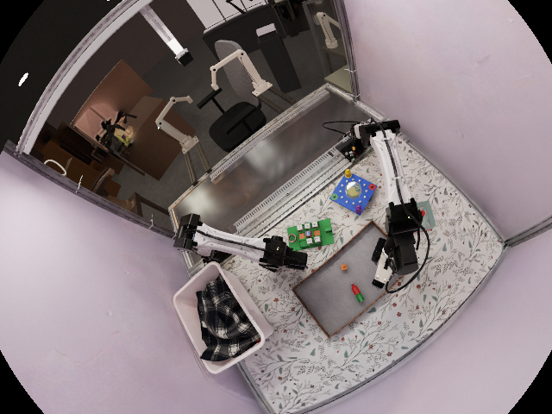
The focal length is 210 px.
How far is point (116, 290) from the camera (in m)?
0.516
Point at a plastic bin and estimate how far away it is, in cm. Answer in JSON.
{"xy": [189, 317], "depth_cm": 71.6}
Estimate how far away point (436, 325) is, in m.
0.514
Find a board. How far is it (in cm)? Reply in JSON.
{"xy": [352, 191], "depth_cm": 75.5}
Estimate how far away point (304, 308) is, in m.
0.720
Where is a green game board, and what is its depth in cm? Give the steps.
Pixel: (328, 237)
Opposite edges: (288, 239), (331, 230)
Size in the image = √((331 - 288)² + (239 - 230)²) = 44 px
True size ≈ 17.5 cm
Distance = focal length · true size / size in the image = 210 · 17.5 / 44 = 83.5 cm
